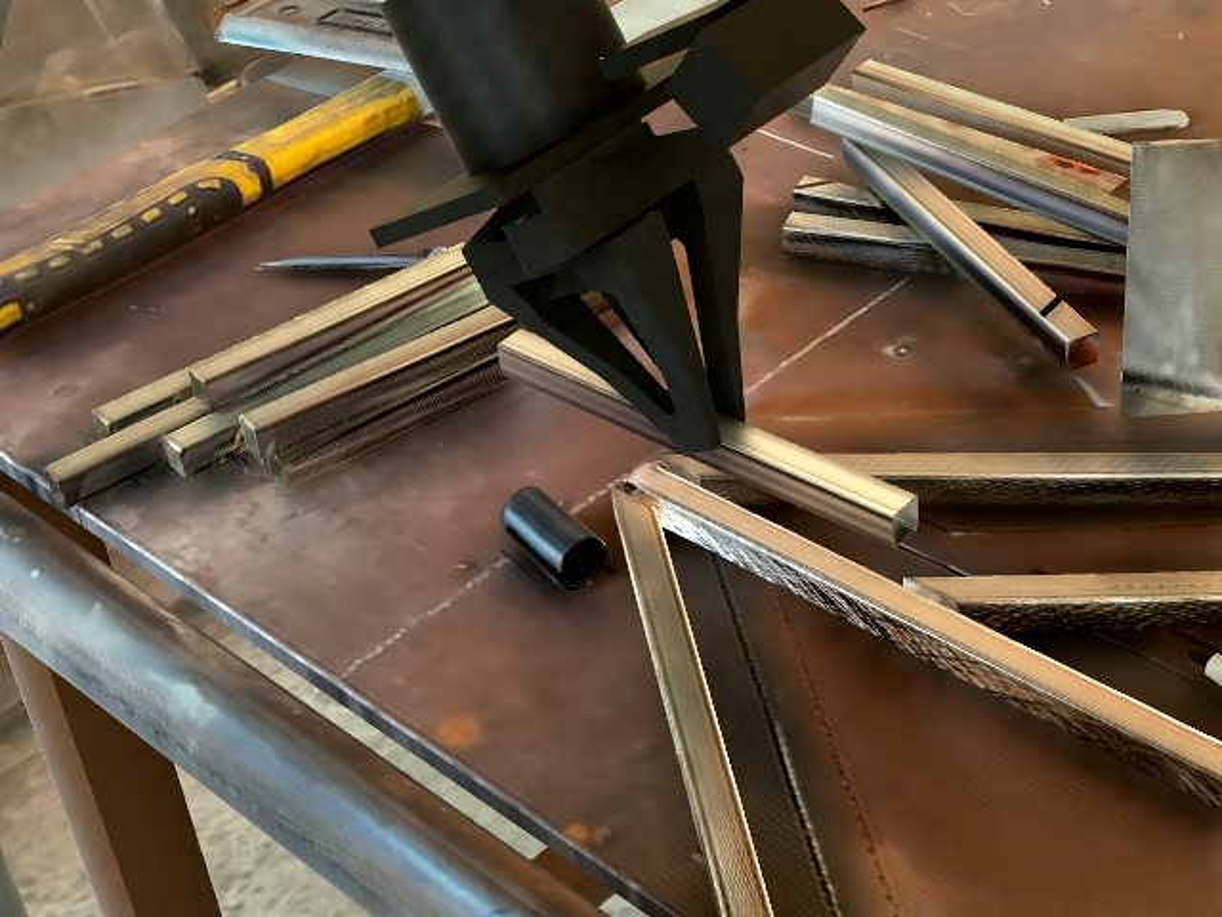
1. How long is the short shiny dark cylinder at (541, 520) physically? [cm]
4
2. 3 centimetres wide hole, the short shiny dark cylinder at (541, 520) pass or not
True or false?
True
3. Which sits in front relative to the camera, the short shiny dark cylinder at (541, 520) or the long thin bar at (455, 274)?
short shiny dark cylinder
4. At what distance from the camera does the marked bar at (913, 188) appear? [cm]
76
